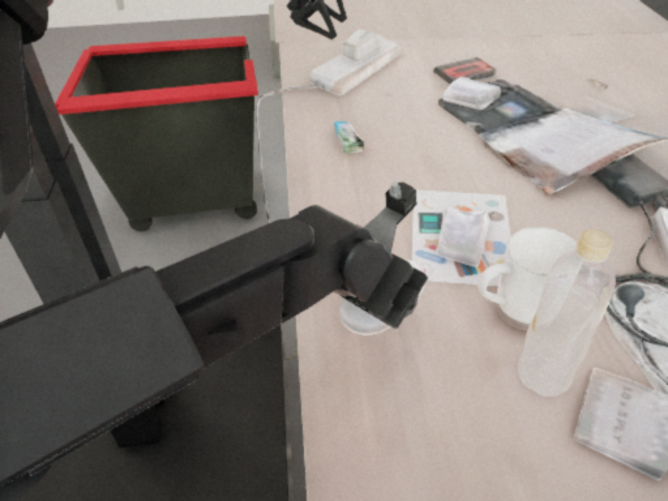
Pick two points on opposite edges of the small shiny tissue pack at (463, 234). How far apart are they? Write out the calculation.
Physical size ≈ 6.7 cm
Endpoints: (441, 230), (485, 239)
Apparent size = √((485 - 441)² + (239 - 230)²) = 45 px
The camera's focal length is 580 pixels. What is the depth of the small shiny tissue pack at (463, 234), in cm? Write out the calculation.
Distance = focal length × physical size / apparent size = 580 × 6.7 / 45 = 86.4 cm
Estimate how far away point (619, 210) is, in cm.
92.1
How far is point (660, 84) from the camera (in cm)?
122.7
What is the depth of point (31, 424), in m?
0.317
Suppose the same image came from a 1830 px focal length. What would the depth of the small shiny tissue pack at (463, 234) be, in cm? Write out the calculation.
Distance = focal length × physical size / apparent size = 1830 × 6.7 / 45 = 272.5 cm
